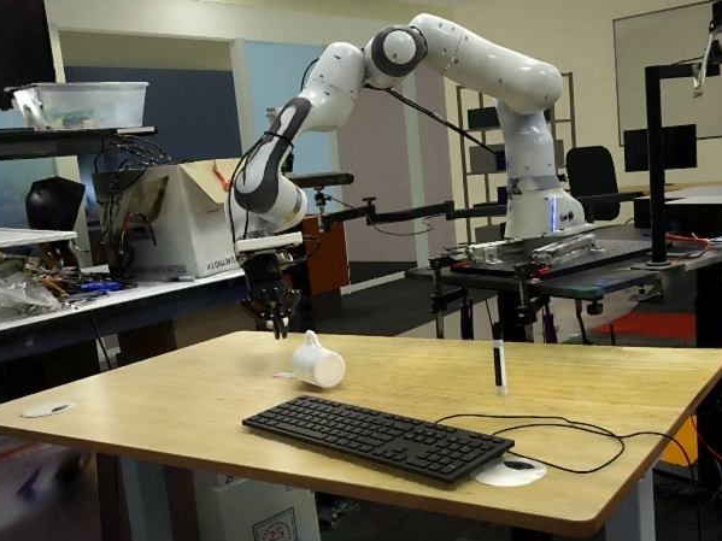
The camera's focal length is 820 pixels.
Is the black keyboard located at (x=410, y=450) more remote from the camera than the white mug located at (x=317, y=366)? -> no
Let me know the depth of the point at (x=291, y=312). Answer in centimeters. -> It's about 166 cm away.
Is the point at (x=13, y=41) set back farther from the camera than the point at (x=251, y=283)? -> yes
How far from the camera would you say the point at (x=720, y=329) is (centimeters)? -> 233 cm.
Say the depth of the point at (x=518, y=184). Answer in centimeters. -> Its depth is about 185 cm.
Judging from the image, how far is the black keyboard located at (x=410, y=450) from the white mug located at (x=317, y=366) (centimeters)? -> roughly 42 cm
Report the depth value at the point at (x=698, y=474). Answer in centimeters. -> Around 246 cm.
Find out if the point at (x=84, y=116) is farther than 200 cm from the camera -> yes
